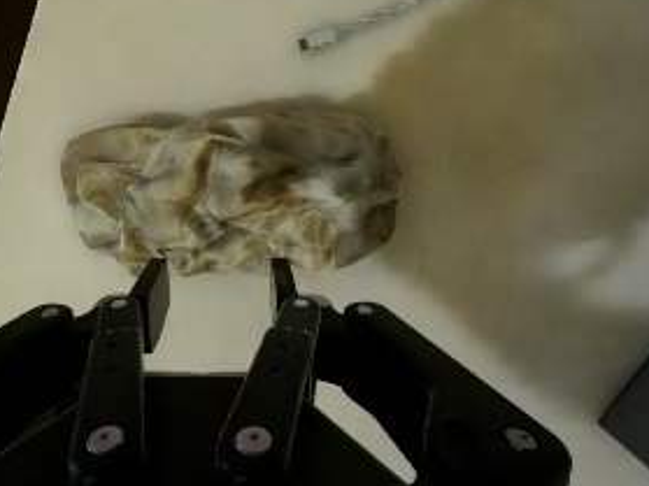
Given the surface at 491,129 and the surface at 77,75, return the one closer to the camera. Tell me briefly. The surface at 77,75 is closer to the camera.
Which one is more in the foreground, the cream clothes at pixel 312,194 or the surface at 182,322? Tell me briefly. Closer: the cream clothes at pixel 312,194
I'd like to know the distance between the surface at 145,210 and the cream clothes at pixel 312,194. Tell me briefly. They're about 11.8 centimeters apart.
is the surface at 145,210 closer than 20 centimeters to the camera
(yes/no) no
